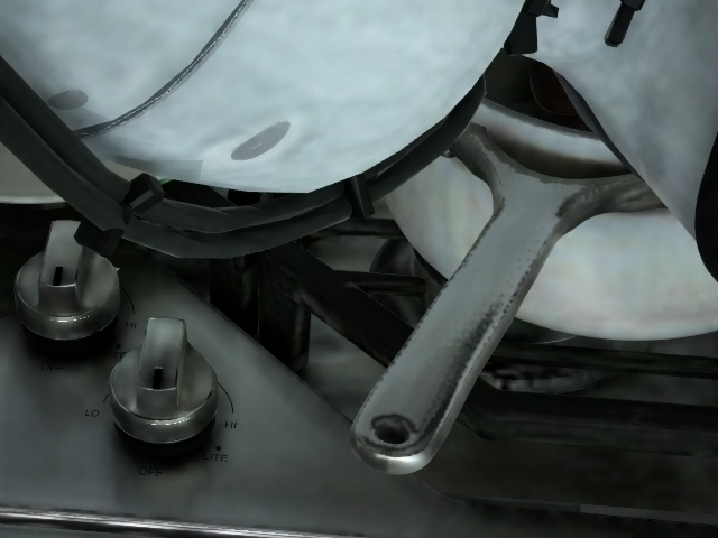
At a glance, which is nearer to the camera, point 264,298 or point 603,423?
point 603,423

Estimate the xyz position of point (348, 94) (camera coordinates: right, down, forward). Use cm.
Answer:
(-0.2, -3.0, 36.6)

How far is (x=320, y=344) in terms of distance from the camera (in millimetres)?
903

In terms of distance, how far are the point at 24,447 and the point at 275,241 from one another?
41.3 cm

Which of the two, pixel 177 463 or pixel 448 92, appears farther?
pixel 177 463

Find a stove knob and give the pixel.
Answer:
(64, 283)

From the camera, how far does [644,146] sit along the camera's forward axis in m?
0.58

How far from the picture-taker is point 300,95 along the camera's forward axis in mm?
361

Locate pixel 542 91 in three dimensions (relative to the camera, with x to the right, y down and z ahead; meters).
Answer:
(0.078, -0.075, 0.888)

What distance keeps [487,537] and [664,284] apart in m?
0.12

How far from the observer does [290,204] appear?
42.7cm

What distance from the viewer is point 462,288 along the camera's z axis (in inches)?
26.05

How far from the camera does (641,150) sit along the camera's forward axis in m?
0.58

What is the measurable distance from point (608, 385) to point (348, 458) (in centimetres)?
13.5

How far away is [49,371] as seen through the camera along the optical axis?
2.765 ft

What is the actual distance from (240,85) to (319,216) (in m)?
0.08

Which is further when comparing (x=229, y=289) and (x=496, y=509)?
(x=229, y=289)

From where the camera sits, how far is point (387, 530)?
31.19 inches
